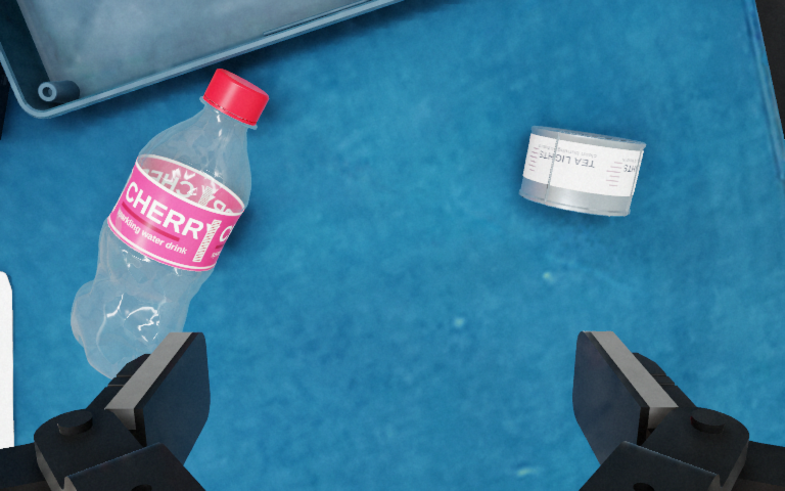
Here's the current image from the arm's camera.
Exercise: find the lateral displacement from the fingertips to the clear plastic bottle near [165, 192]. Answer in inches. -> left by 4 inches
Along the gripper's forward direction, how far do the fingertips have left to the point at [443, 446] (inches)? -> ~9 inches
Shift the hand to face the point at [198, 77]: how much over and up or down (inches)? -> left by 4 inches and up by 3 inches
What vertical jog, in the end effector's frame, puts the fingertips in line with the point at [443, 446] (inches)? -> down by 7 inches
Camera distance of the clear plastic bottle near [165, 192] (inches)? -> ~12 inches
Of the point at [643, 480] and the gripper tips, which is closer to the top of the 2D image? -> the gripper tips
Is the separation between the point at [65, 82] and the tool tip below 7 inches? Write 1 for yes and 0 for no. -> 0
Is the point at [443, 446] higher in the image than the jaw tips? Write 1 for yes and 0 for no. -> 0
